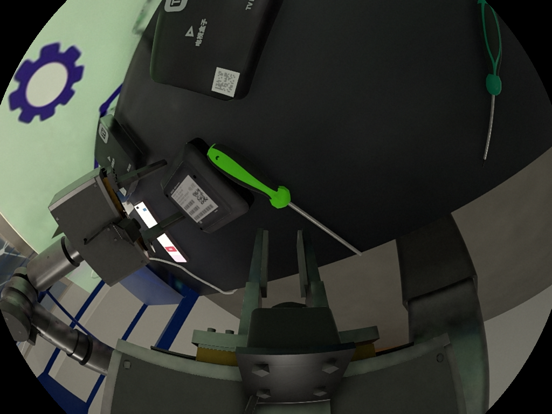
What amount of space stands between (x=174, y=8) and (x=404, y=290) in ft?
1.727

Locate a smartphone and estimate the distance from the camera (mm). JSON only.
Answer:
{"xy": [177, 253], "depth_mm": 409}

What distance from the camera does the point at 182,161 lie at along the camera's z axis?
0.683 ft

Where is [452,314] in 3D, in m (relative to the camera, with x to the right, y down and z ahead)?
(0.292, 0.177, 0.211)

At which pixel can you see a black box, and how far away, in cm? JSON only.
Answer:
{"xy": [199, 193], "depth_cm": 22.8}

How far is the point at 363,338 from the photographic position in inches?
2.58

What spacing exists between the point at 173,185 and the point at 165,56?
6.09 inches

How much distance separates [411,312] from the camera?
0.917 feet

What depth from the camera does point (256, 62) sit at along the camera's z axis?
13.5 cm

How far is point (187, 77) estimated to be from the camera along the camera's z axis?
14.1cm

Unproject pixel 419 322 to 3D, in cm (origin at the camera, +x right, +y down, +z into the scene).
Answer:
(25.0, 20.2, 25.1)

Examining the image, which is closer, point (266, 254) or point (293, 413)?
point (293, 413)

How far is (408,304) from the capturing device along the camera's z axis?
29.7 centimetres

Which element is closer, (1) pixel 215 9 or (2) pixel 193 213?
(1) pixel 215 9

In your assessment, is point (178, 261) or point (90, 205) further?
point (178, 261)

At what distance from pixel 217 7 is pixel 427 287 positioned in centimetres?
47.9

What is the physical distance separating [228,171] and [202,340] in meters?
0.163

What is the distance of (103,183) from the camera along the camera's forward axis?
0.176 m

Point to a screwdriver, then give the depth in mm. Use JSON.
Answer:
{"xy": [225, 157], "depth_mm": 195}

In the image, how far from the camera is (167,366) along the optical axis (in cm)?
5.3
